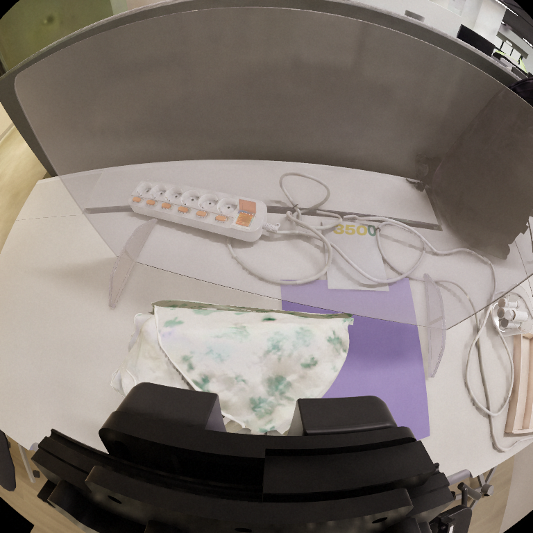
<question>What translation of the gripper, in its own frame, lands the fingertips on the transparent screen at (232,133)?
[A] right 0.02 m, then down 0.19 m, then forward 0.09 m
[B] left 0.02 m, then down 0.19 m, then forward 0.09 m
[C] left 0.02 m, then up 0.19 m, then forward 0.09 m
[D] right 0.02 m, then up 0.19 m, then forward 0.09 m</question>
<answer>C</answer>
